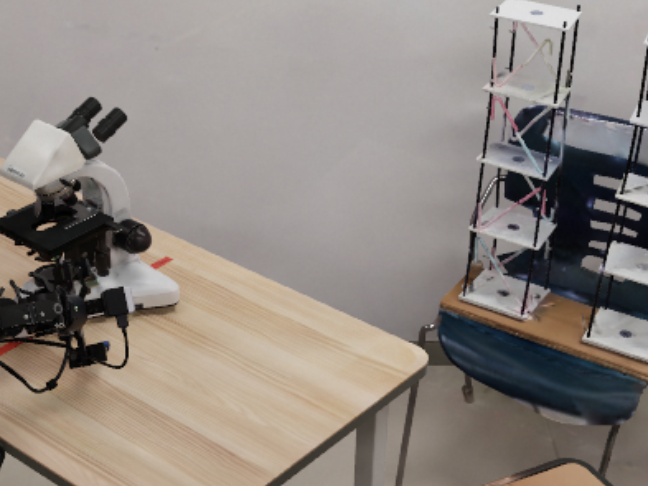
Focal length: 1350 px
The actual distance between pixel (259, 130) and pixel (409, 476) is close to 0.9 m.
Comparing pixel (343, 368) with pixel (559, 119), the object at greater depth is pixel (559, 119).
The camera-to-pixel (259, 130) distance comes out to 3.1 m.
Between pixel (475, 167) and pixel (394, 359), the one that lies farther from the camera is pixel (475, 167).
